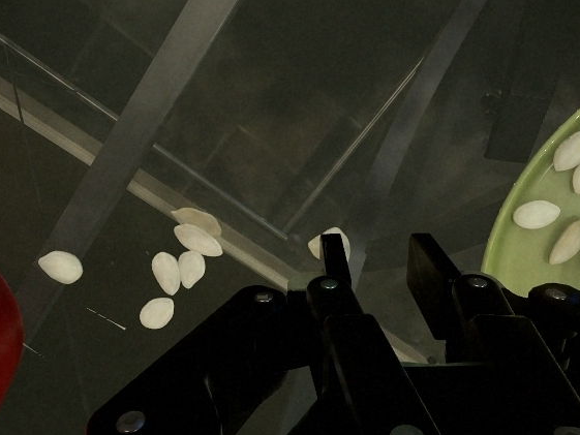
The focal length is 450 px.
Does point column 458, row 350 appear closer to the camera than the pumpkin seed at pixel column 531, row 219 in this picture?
yes
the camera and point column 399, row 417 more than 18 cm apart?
no
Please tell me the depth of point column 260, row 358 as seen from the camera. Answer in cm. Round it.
around 12 cm
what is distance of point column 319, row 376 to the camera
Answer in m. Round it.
around 0.12 m
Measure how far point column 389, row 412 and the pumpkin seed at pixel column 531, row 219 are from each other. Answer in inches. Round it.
around 5 in
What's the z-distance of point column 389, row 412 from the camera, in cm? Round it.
around 7 cm
